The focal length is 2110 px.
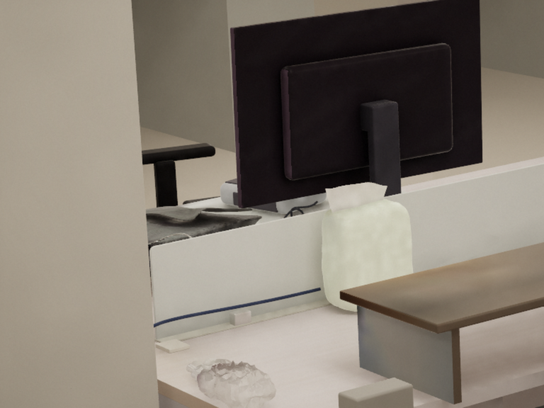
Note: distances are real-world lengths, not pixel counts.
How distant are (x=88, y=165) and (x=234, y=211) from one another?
861 mm

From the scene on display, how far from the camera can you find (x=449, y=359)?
3152 millimetres

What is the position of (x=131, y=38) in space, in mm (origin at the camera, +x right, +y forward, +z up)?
(-210, 3156, 247)

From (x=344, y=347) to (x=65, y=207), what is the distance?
0.58 meters

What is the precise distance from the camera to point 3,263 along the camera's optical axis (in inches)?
122.05

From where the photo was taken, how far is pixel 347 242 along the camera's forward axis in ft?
11.81

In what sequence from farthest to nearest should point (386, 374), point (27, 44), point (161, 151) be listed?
point (161, 151) → point (386, 374) → point (27, 44)

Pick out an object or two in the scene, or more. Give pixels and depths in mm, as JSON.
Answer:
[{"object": "chair", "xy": [171, 199], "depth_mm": 5270}, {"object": "black monitor", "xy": [360, 103], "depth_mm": 3892}, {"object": "clear plastic wrapper", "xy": [228, 387], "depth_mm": 3166}]

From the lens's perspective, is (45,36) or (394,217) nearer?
(45,36)

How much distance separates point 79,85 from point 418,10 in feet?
3.39

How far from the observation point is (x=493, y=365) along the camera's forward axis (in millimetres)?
3333

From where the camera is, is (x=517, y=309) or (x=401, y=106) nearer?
(x=517, y=309)

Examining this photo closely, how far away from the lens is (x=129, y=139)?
318.3 centimetres

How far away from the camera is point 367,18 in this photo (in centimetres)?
390.4

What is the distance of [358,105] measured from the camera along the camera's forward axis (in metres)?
3.89

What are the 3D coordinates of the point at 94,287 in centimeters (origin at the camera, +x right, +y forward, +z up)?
(-26.8, 319.4, -12.7)

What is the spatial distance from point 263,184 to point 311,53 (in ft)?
0.83

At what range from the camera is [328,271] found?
11.982 ft
